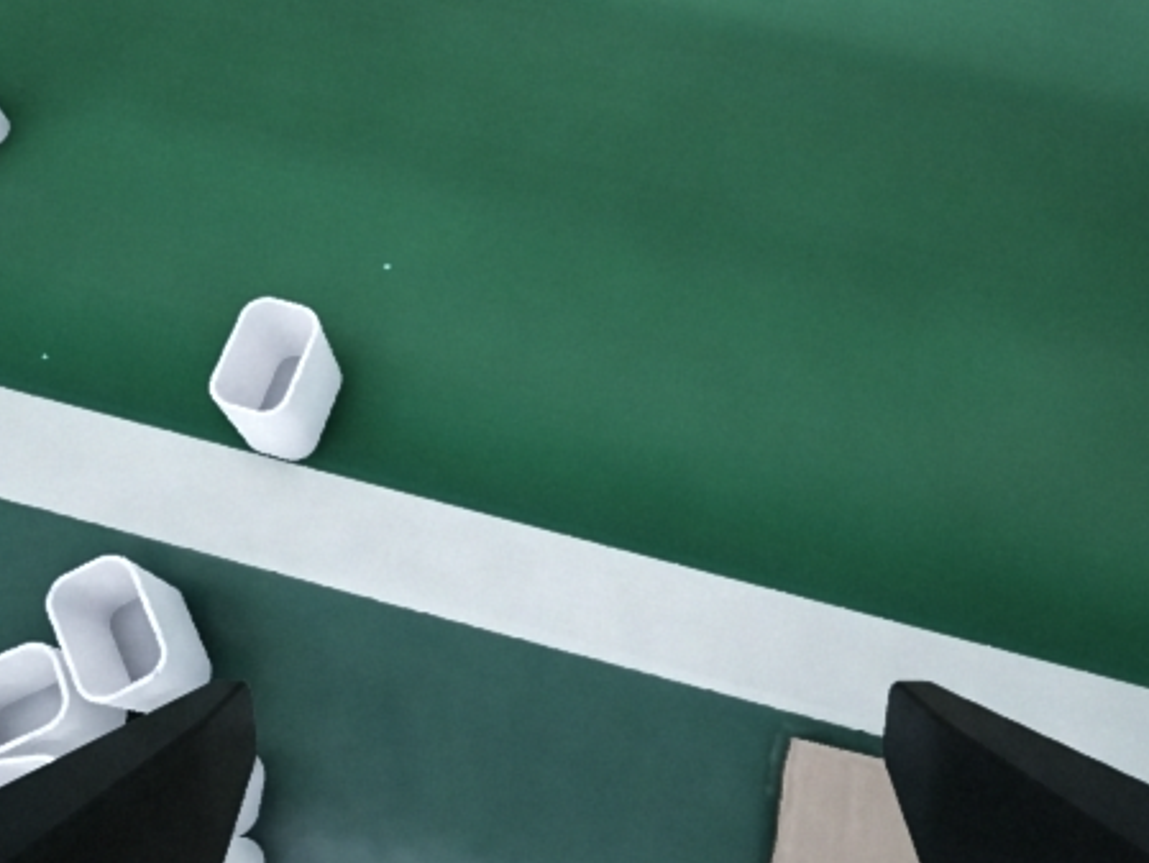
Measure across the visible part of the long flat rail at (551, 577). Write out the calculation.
Actual span ≈ 4.0 cm
Opposite edges: (535, 642), (563, 535)
Span in the image = √((563 − 535)² + (642 − 535)²) = 111 px
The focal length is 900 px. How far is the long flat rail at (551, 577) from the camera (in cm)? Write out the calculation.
Distance from the camera = focal length × actual span ÷ span in the image = 900 × 4.0 ÷ 111 = 32.4 cm
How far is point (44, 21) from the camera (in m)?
0.402
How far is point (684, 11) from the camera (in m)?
0.413
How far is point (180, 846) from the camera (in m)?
0.087
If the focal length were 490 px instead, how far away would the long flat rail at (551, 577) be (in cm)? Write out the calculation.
Distance from the camera = focal length × actual span ÷ span in the image = 490 × 4.0 ÷ 111 = 17.7 cm
